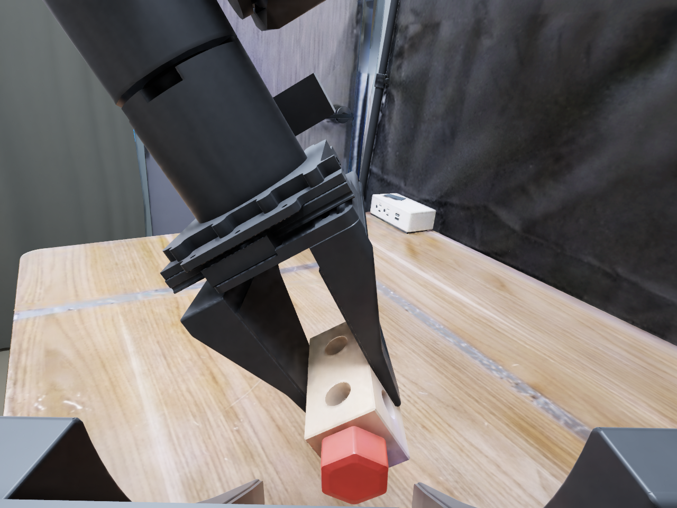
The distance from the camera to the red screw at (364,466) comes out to 14.8 cm.
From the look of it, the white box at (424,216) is 91.3 cm from the camera.
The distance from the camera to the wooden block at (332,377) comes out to 18.1 cm.
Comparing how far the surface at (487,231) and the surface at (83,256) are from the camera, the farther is the surface at (487,231).
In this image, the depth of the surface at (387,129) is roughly 110.4 cm.
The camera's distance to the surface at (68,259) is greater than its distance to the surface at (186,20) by 52.4 cm.
